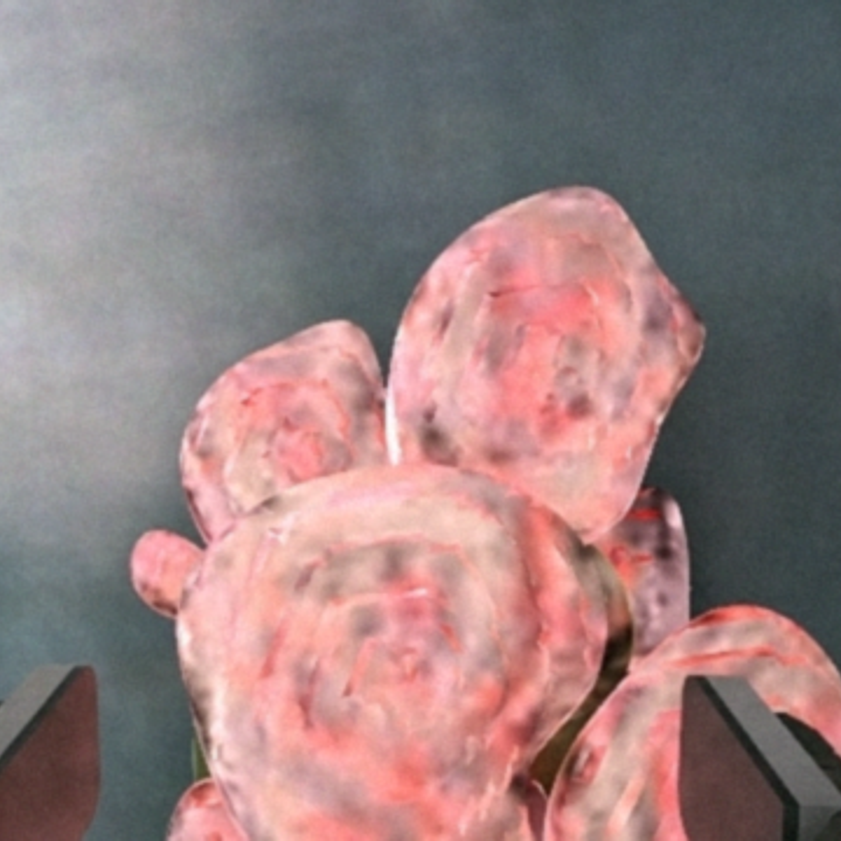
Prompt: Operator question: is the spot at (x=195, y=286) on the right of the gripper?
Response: No.

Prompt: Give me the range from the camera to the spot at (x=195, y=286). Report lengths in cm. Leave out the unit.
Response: 24.4

